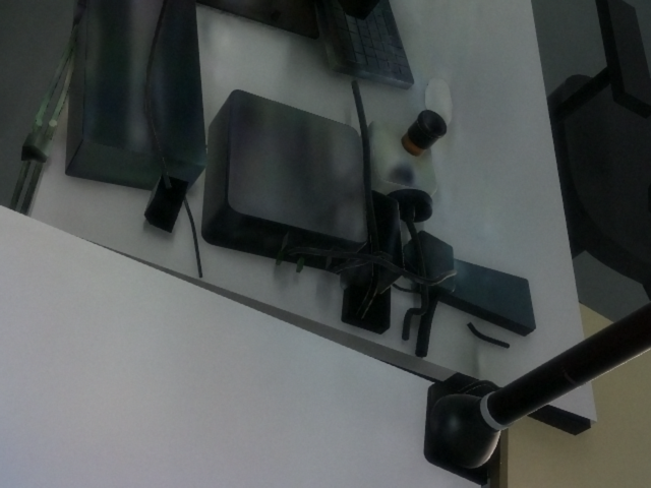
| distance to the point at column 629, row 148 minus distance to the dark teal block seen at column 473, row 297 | 86 centimetres. |
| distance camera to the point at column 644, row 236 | 162 centimetres. |
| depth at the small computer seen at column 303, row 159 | 82 centimetres. |
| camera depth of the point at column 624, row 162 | 171 centimetres. |
